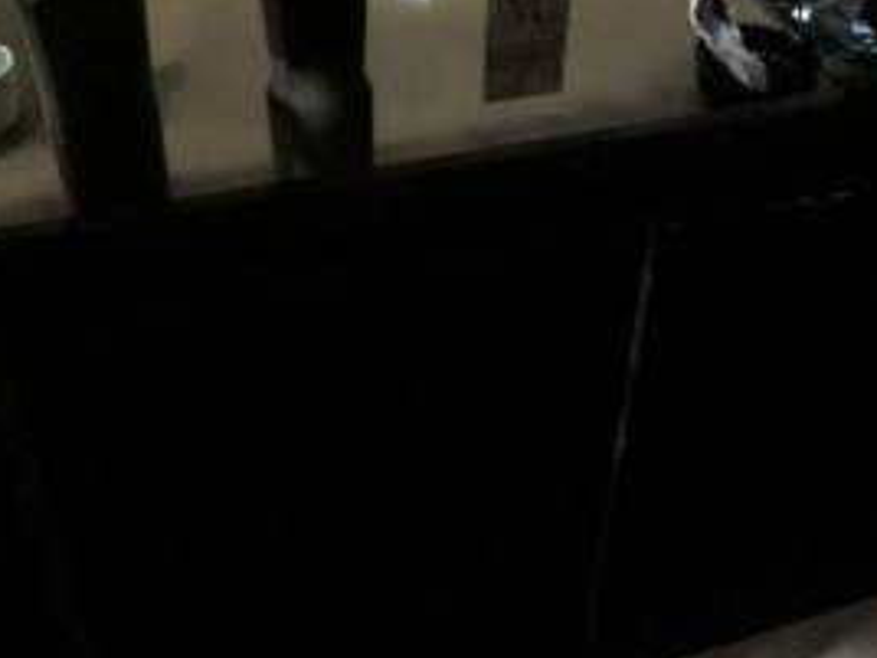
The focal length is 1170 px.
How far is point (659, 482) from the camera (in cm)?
147.0
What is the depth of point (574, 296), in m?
1.228
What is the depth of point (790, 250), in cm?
128.5
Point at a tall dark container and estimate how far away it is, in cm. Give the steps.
Position in the image: (312, 109)
Opposite edges: (268, 52), (366, 50)
Apparent span = sqrt((366 - 268)^2 + (52 - 50)^2) = 98 px
True span: about 8.5 cm
Distance from the camera = focal length * true span / apparent span = 1170 * 8.5 / 98 = 101.5 cm
